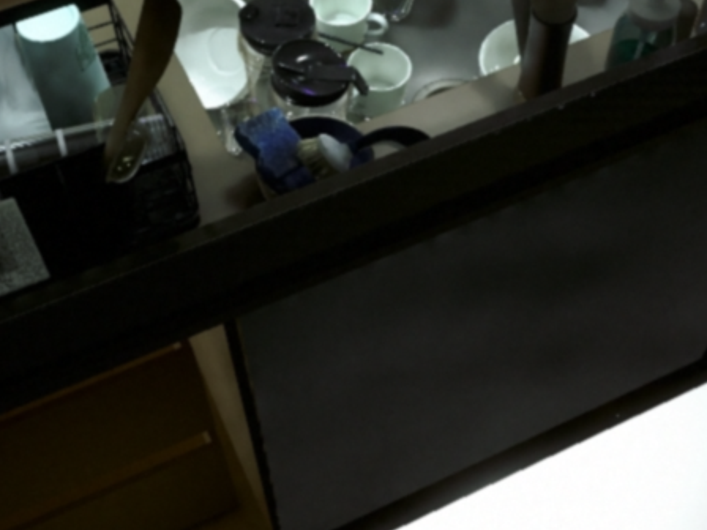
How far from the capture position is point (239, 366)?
1250 millimetres

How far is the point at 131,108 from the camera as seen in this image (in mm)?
1024

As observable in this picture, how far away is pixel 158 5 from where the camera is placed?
0.975 meters

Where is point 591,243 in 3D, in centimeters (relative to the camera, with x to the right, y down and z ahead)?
(31.0, -2.8, 139.5)

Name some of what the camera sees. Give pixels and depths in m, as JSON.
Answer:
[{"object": "wooden spatula", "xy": [153, 43], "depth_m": 0.992}, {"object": "utensil", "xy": [125, 164], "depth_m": 1.006}, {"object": "black container", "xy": [44, 182], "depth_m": 1.078}]

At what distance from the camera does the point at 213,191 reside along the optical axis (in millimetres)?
1192

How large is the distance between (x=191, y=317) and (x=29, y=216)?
0.191m

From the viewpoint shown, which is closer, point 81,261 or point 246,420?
point 81,261

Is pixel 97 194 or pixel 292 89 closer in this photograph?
pixel 97 194

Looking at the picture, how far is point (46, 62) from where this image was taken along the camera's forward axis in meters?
1.135

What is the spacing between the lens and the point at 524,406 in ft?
5.773

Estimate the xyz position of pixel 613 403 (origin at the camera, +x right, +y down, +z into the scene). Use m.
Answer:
(0.498, 0.265, 2.049)

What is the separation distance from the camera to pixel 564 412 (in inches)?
73.76

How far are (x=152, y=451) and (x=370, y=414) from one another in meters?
0.317

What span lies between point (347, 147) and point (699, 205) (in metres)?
0.568

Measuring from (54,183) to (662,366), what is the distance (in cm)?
122.6

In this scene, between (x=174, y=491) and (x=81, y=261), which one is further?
(x=174, y=491)

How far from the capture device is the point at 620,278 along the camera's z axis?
5.009 feet
